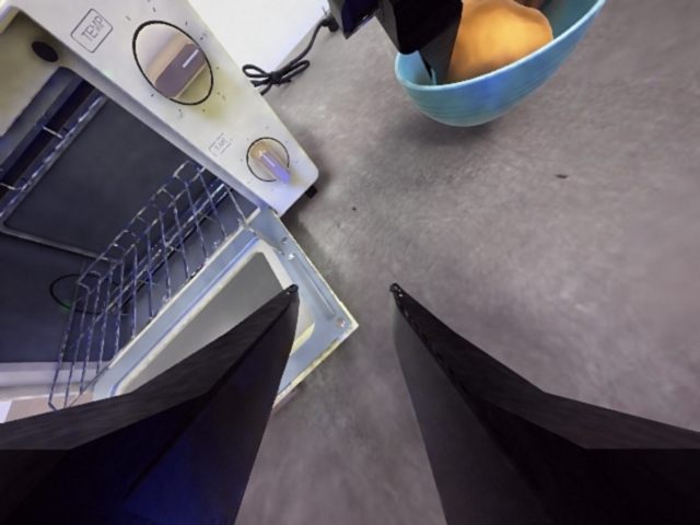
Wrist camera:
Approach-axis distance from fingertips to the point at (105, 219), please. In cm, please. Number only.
21.9
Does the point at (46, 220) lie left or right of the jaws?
left
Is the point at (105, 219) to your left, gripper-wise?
Yes.
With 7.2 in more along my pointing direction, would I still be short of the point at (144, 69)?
No.
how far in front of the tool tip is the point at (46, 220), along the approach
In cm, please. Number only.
18.8
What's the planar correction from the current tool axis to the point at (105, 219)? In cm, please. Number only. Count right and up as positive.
[-35.3, -3.2]
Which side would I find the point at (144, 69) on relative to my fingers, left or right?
left
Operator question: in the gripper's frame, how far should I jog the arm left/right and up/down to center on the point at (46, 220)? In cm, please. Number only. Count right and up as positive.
[-39.3, -2.4]
